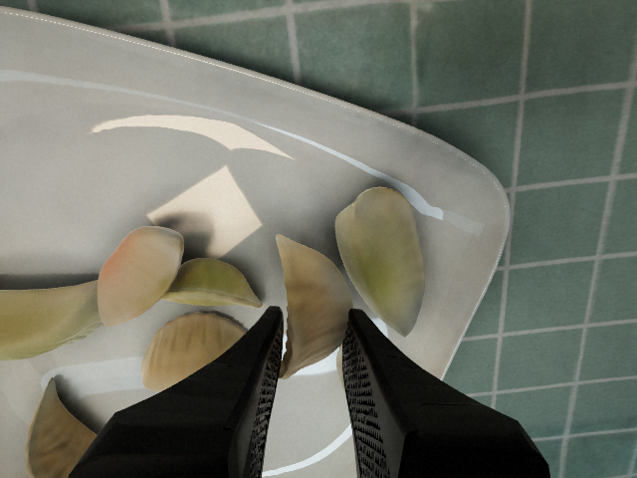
In the real scene, the pinkish dumpling at (145, 264) and the green dumpling at (378, 266) are separated by 9.0 centimeters, point to point.
From the viewpoint of this photo, the pinkish dumpling at (145, 264) is 11.6 centimeters away.
As for pixel (51, 433) and the green dumpling at (378, 266), the farther away is pixel (51, 433).
The depth of pixel (564, 321) is 16.3 centimeters.
Comparing pixel (417, 102) with pixel (570, 242), the object at greater depth is pixel (570, 242).
Between pixel (138, 40) and pixel (636, 241), the one that lies farther from the camera is pixel (636, 241).
Measured point to point, pixel (417, 102) and pixel (636, 241) are 13.3 centimeters apart.
Pixel (138, 40) lies at a distance from pixel (51, 433) of about 17.7 centimeters.
